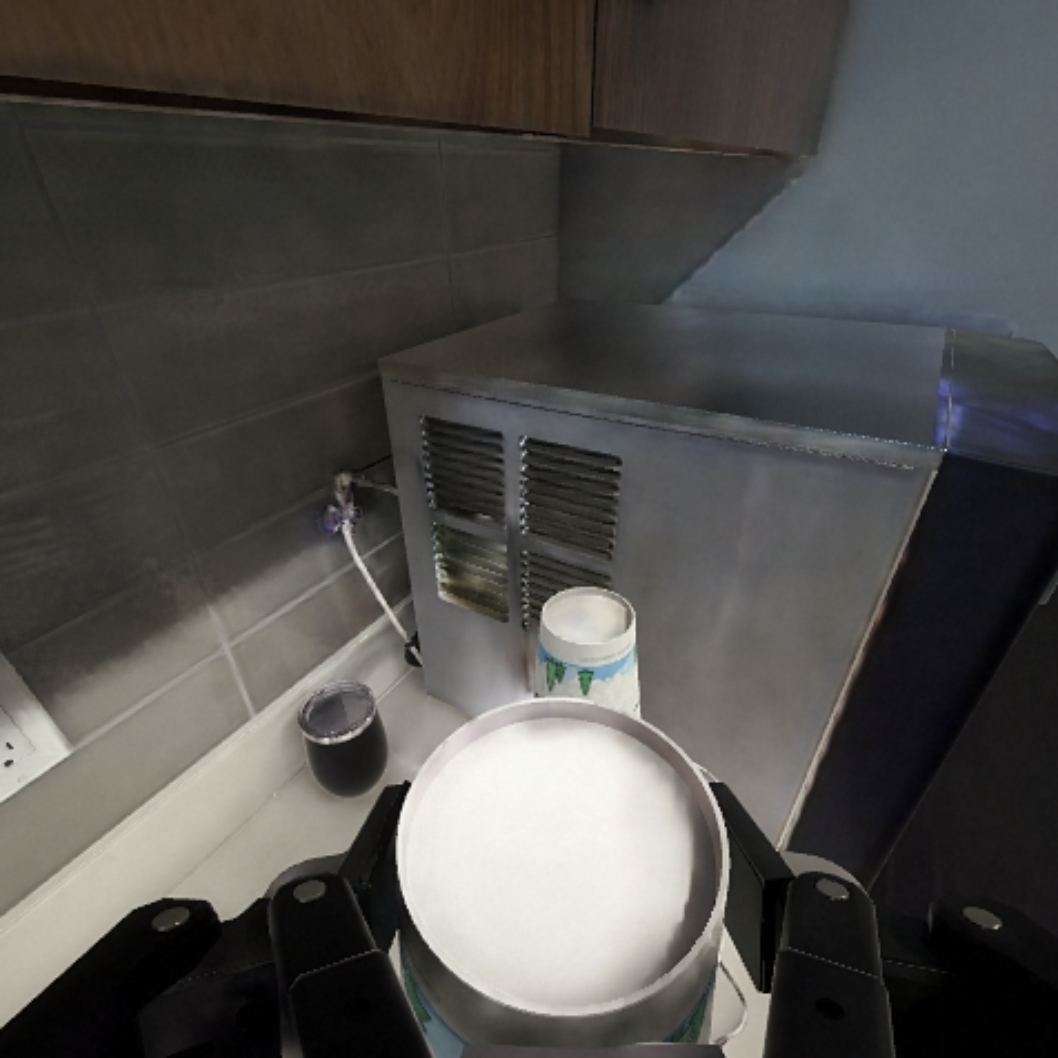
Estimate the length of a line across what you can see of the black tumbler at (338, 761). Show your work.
Real size ≈ 8.4 cm
Opposite edges: (311, 771), (388, 744)
Size in pixels = √((388 - 311)² + (771 - 744)²) = 82 px
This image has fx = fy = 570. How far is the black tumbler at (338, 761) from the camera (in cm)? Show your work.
Distance from the camera = focal length × real size / size in pixels = 570 × 8.4 / 82 = 58.4 cm
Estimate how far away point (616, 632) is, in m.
0.357
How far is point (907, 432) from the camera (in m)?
0.365
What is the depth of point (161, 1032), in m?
0.078
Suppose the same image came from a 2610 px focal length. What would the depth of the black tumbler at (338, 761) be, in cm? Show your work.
Distance from the camera = focal length × real size / size in pixels = 2610 × 8.4 / 82 = 267.4 cm
